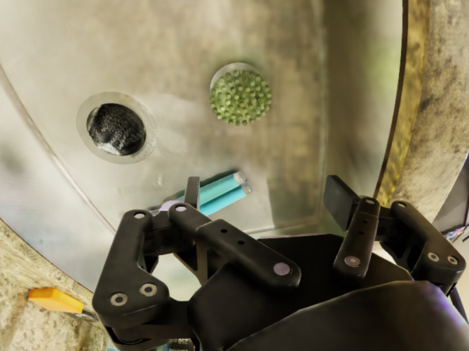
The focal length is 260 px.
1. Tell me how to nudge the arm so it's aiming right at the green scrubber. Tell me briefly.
About 0.004 m to the left and 0.043 m up.
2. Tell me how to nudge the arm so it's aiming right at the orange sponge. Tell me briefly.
About 0.271 m to the left and 0.218 m down.
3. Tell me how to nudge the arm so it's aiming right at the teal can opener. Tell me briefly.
About 0.018 m to the left and 0.103 m down.
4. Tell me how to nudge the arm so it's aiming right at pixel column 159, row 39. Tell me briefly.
About 0.090 m to the left and 0.108 m up.
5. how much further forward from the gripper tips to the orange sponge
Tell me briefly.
About 0.046 m, forward only.
